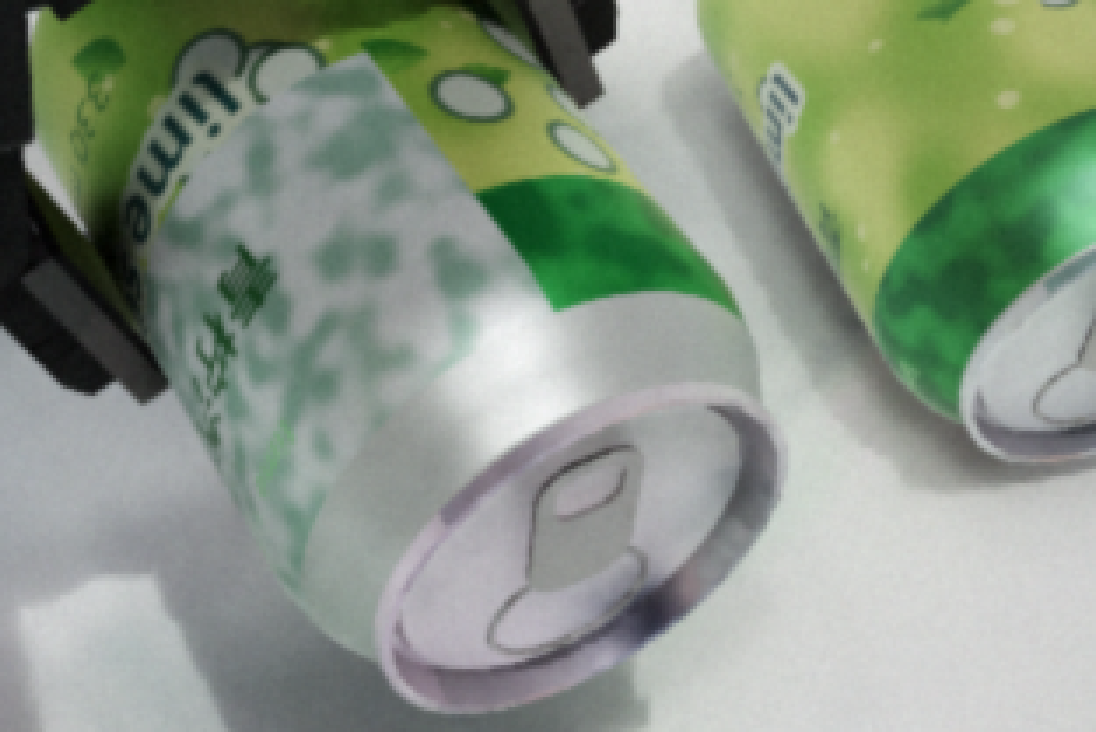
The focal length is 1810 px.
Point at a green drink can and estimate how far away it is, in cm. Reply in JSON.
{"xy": [414, 467], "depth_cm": 19.6}
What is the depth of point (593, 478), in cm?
20.6
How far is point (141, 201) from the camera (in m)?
0.23
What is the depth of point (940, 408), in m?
0.30
